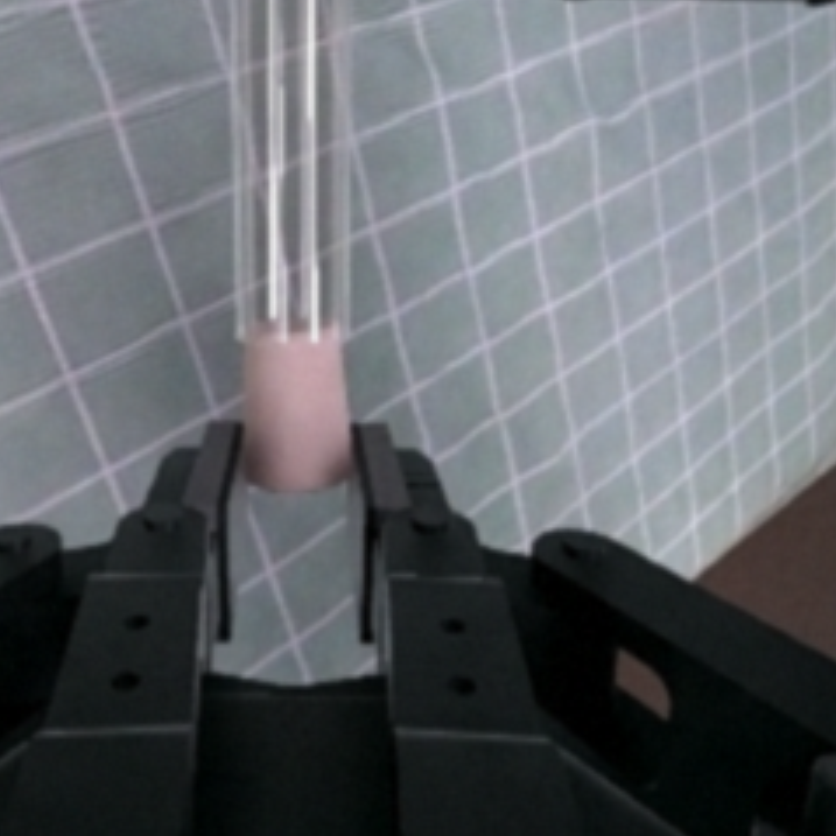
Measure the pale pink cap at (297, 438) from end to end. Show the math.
Real span ~ 2.4 cm
Edges: (297, 347), (297, 493)
Span in the image = 493 - 347 = 146 px
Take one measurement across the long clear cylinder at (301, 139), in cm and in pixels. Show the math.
Real span ~ 1.8 cm
Edges: (235, 139), (349, 139)
Span in the image = 349 - 235 = 114 px
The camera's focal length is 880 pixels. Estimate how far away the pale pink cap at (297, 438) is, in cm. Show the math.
Depth = focal length * real span / span in the image = 880 * 2.4 / 146 = 14.5 cm
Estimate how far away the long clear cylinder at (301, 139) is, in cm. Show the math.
Depth = focal length * real span / span in the image = 880 * 1.8 / 114 = 13.9 cm
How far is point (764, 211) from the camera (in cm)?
53.8
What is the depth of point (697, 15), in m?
0.467
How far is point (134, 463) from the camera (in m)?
0.325
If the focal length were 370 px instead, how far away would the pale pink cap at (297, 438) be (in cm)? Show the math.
Depth = focal length * real span / span in the image = 370 * 2.4 / 146 = 6.1 cm
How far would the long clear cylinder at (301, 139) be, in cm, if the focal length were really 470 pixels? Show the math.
Depth = focal length * real span / span in the image = 470 * 1.8 / 114 = 7.4 cm
